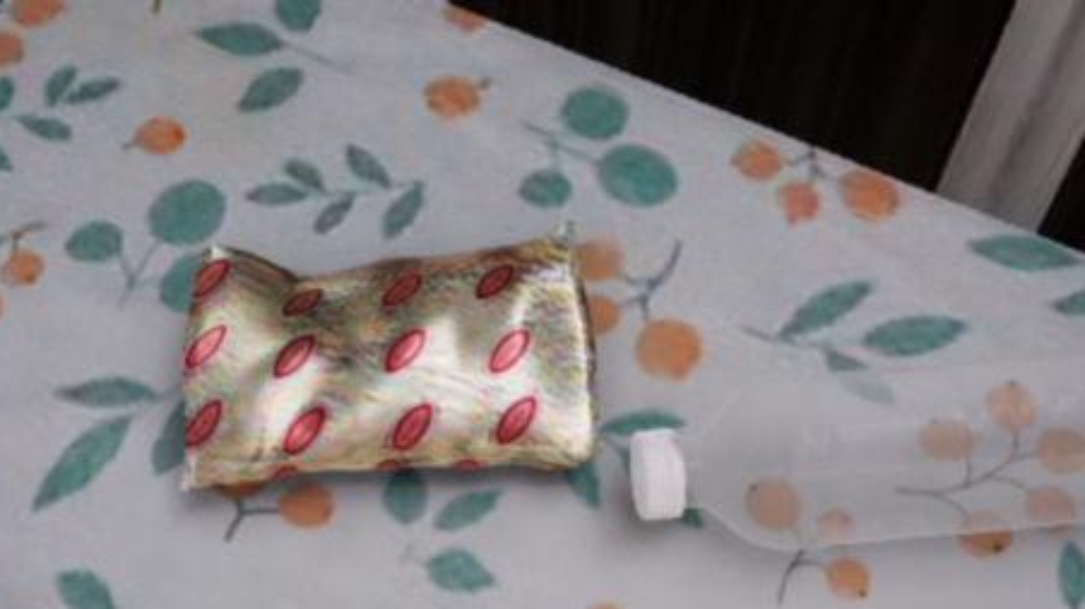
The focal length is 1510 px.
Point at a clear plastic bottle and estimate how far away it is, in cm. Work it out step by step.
Position in the image: (956, 439)
Edge pixels: (899, 366), (913, 536)
Size in the image = sqrt((913 - 899)^2 + (536 - 366)^2) = 171 px
True size: about 6.0 cm
Distance = focal length * true size / size in the image = 1510 * 6.0 / 171 = 53.0 cm
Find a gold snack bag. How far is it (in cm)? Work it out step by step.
Position in the image: (383, 391)
Edge pixels: (183, 368), (594, 343)
Size in the image = sqrt((594 - 183)^2 + (368 - 343)^2) = 412 px
True size: about 15.0 cm
Distance = focal length * true size / size in the image = 1510 * 15.0 / 412 = 55.0 cm
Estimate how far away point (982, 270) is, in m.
0.63
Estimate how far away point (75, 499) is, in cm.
55.2
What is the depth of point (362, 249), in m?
0.62
